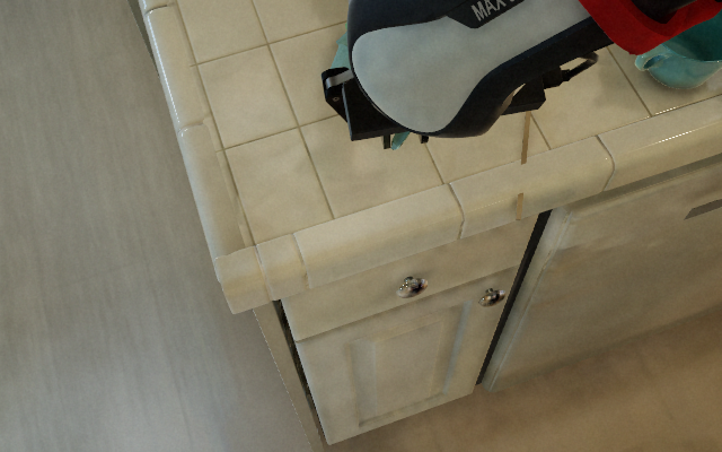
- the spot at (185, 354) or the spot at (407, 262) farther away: The spot at (185, 354)
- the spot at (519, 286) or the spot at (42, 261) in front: The spot at (519, 286)
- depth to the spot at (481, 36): 34.9 centimetres
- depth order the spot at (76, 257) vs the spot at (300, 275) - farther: The spot at (76, 257)
